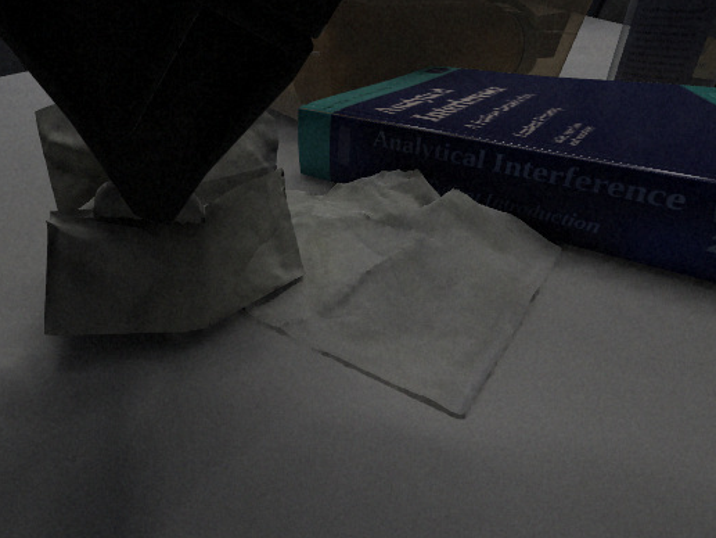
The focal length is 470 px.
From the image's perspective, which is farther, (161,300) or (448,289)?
(448,289)

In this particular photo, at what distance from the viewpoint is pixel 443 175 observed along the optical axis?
0.25 m

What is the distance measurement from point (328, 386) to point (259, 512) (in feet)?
0.14

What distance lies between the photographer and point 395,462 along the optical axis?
0.406ft

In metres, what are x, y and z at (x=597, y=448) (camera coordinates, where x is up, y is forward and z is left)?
(-0.047, 0.133, -0.062)

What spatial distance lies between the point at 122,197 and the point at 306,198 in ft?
0.45

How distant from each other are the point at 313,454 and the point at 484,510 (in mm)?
42

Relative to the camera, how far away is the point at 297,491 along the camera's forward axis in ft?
0.37

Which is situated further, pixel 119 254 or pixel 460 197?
pixel 460 197

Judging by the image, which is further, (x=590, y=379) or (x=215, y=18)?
(x=590, y=379)

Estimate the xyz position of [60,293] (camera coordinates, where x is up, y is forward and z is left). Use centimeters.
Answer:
(-0.8, 13.6, 9.4)

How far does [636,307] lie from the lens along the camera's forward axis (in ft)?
0.63

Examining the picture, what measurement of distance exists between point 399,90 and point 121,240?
23.9 centimetres

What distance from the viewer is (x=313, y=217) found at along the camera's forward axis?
9.02 inches

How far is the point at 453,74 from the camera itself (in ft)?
1.25

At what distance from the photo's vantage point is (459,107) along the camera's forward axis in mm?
283

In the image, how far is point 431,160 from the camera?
0.25 m
